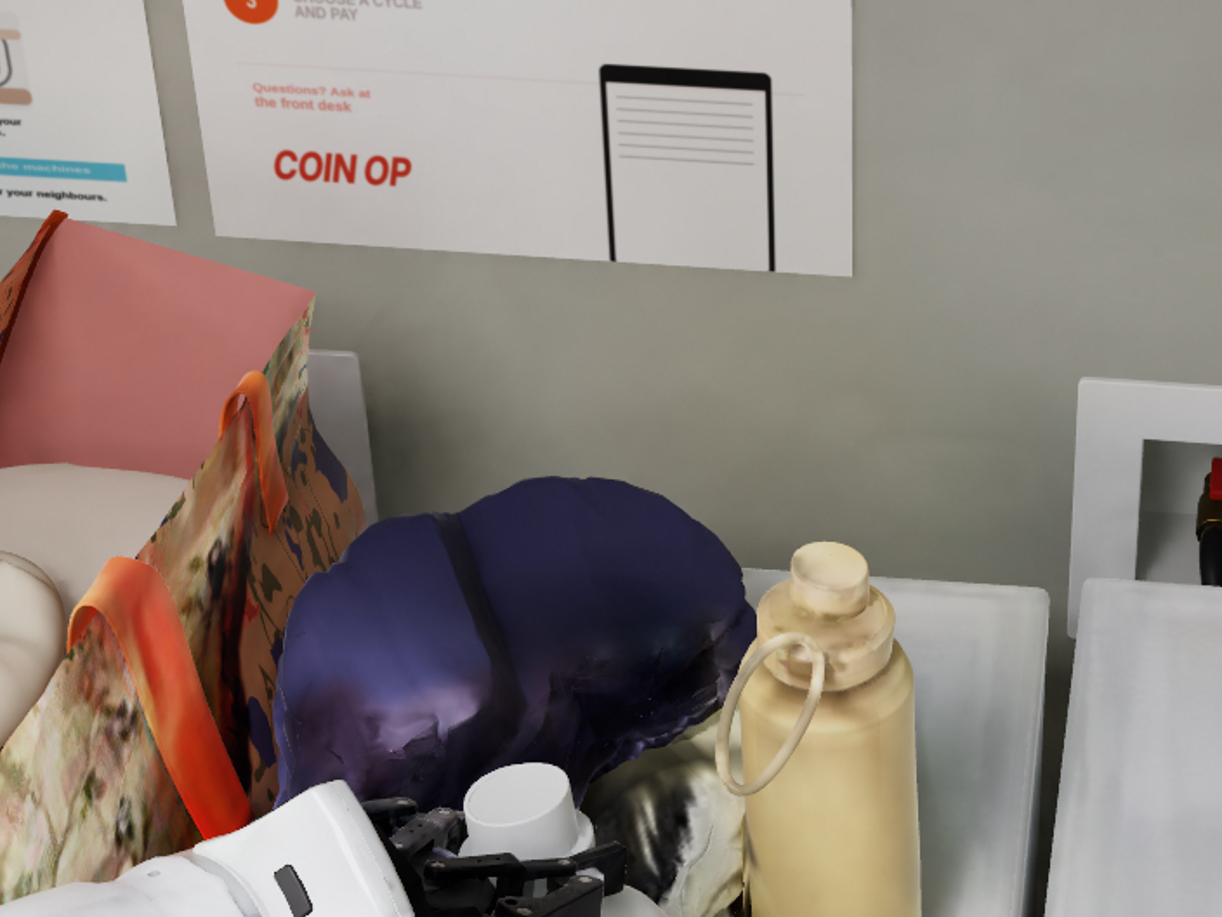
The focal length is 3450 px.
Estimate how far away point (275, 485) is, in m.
1.879
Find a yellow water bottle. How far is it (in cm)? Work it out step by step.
Location: (846, 858)
Edge pixels: (746, 824), (918, 818)
Size in pixels = sqrt((918 - 746)**2 + (824 - 818)**2) = 172 px
Real size ~ 8.9 cm
Depth = focal length * real size / size in pixels = 3450 * 8.9 / 172 = 178.5 cm
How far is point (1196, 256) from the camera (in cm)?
211.2
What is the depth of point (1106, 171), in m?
2.085
